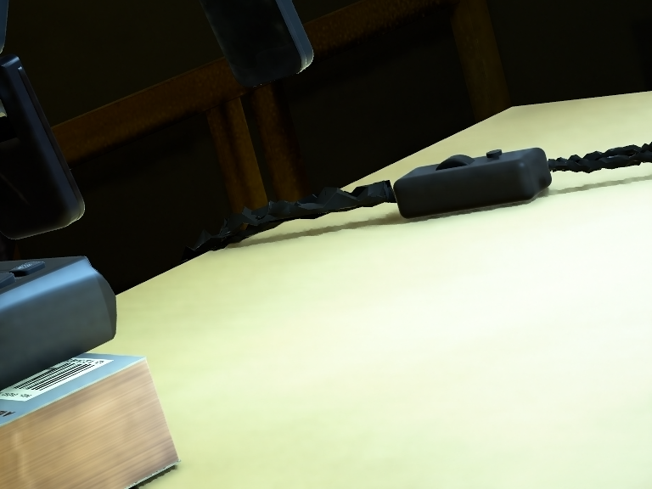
Input: If I'm looking through this camera, how far away is the lamp power cord located at x=627, y=155?
Output: 84.8 cm
Input: If I'm looking through this camera, how far away is pixel x=487, y=124?
Output: 102.1 cm
Input: If I'm looking through this camera, how far away is pixel x=417, y=188?
Output: 87.7 cm
Input: If I'm looking through this camera, how far away is pixel x=556, y=401?
Output: 63.2 cm
Input: If I'm looking through this camera, how far away is pixel x=300, y=302?
Output: 81.1 cm
Input: If I'm looking through this camera, how far away is pixel x=323, y=304?
Output: 80.0 cm
Input: Tell me the distance from the camera to pixel x=256, y=347.
Output: 77.0 cm
